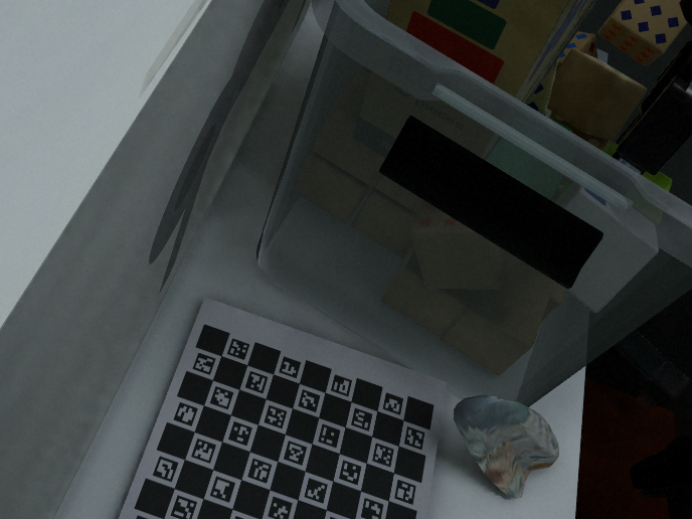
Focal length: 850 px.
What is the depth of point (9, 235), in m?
0.188
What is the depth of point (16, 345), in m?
0.200
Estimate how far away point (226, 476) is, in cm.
54.7
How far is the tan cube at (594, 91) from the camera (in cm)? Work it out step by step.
Physical size: about 6.3 cm
Edges: (574, 126), (610, 66)
Size in pixels = sqrt((610 - 574)^2 + (126 - 66)^2) = 70 px
Distance from the camera = focal length * physical size / size in pixels = 850 * 6.3 / 70 = 76.5 cm
